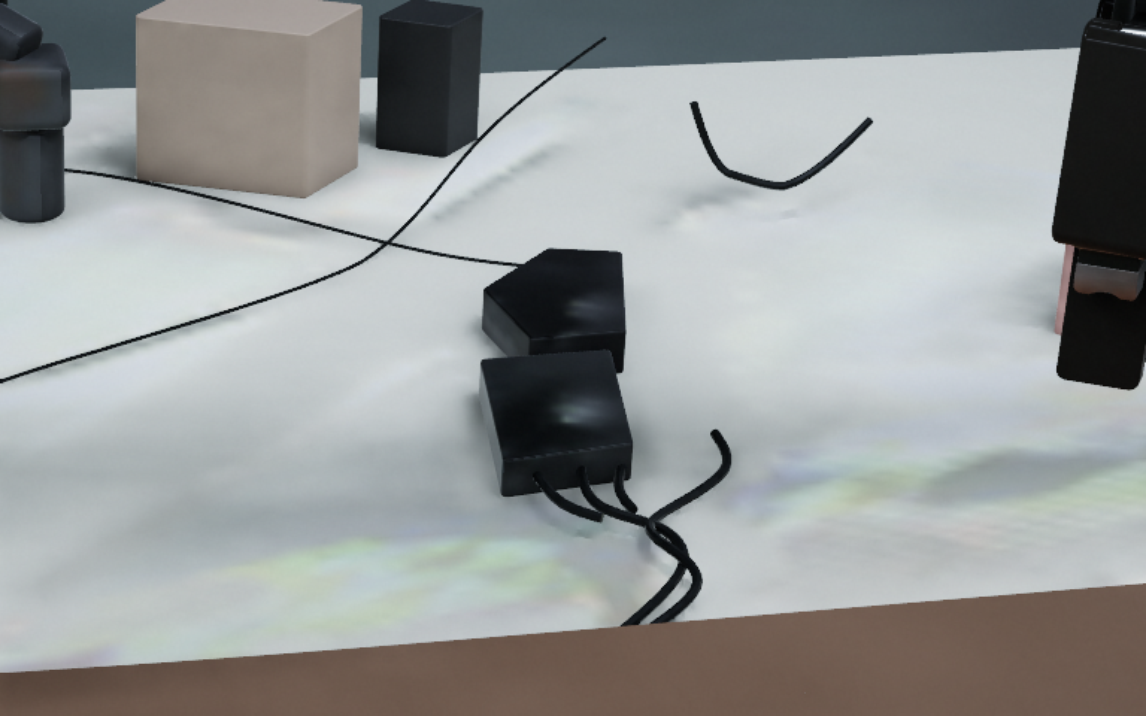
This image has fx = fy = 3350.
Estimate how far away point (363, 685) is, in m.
1.484
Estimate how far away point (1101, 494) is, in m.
1.695
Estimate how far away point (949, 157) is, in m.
2.071
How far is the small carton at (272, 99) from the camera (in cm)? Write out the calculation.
Real span ≈ 13.2 cm
Endpoints: (136, 99), (359, 99)
Span in pixels = 359 - 136 = 223 px
Distance from the camera = focal length · real span / span in pixels = 3350 · 13.2 / 223 = 198.3 cm
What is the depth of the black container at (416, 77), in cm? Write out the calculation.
Real span ≈ 6.5 cm
Endpoints: (377, 76), (480, 81)
Span in pixels = √((480 - 377)² + (81 - 76)²) = 103 px
Distance from the camera = focal length · real span / span in pixels = 3350 · 6.5 / 103 = 211.4 cm
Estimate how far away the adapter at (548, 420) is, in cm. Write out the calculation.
Real span ≈ 7.1 cm
Endpoints: (486, 429), (625, 410)
Span in pixels = √((625 - 486)² + (429 - 410)²) = 140 px
Distance from the camera = focal length · real span / span in pixels = 3350 · 7.1 / 140 = 169.9 cm
